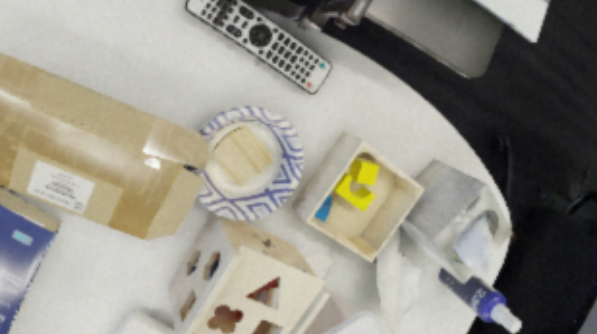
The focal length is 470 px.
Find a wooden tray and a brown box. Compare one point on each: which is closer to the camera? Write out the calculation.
Wooden tray: pixel (381, 215), depth ≈ 69.2 cm
Brown box: pixel (93, 138), depth ≈ 51.2 cm
Compare the depths: 51.2 < 69.2
Closer: brown box
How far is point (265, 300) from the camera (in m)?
0.679
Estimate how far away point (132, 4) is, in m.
0.543
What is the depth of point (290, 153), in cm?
61.7
